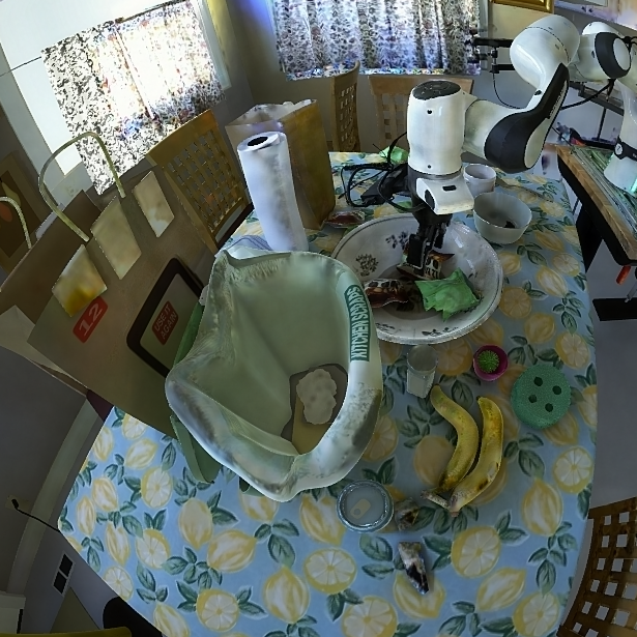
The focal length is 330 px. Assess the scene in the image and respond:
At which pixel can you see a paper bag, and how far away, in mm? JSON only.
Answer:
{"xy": [82, 302], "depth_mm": 287}

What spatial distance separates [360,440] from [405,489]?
20.6 cm

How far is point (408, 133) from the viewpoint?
420 millimetres

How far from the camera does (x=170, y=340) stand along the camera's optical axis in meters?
0.427

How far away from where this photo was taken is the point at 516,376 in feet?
1.576

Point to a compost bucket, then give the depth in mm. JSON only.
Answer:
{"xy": [254, 382], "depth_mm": 416}

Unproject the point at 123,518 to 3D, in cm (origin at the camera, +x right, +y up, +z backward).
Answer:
(-36.7, -36.8, -46.2)

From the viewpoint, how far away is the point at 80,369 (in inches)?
11.31

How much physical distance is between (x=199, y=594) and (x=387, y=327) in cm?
55.9

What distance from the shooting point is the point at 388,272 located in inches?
25.92

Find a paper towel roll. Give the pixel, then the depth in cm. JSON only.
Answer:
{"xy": [255, 155], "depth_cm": 55.1}

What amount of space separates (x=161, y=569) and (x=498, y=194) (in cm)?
104.3

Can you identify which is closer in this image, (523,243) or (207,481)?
(207,481)

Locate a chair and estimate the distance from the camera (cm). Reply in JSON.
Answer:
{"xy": [599, 552], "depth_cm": 39.8}

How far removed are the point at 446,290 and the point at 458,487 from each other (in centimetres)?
33.8

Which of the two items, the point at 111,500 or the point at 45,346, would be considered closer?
the point at 45,346

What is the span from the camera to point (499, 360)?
0.493 meters

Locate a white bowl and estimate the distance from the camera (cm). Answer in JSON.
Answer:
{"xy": [510, 208], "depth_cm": 67.6}

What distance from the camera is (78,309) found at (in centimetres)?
28.2

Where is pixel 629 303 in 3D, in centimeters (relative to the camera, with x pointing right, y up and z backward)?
(150.2, 5.5, -109.5)

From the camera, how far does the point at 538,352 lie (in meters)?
0.494
